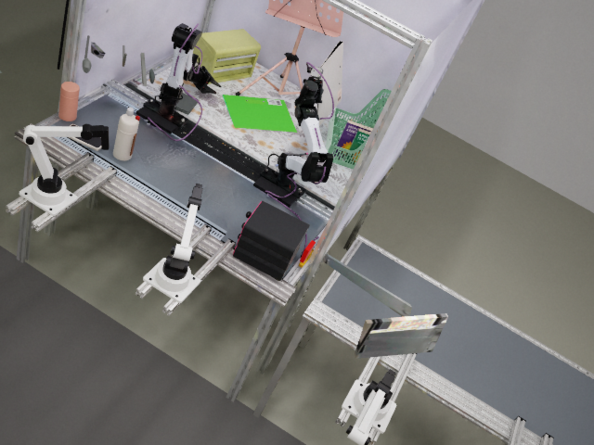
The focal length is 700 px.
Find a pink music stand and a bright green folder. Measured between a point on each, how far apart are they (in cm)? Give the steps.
Pink music stand: pixel (306, 10), depth ≈ 314.8 cm
Bright green folder: pixel (239, 111), depth ≈ 330.6 cm
Gap in the image plane ≈ 52.9 cm
Depth gap = 330.6 − 314.8 = 15.8 cm
Straight-line distance = √(gap in the image plane² + depth gap²) = √(52.9² + 15.8²) = 55.2 cm
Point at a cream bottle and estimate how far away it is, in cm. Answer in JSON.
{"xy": [122, 145], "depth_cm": 274.3}
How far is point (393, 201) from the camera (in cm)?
452.1
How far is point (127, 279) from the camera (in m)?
3.37
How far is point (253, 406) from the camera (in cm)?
308.7
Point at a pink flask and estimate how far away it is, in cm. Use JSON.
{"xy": [71, 106], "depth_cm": 281.6}
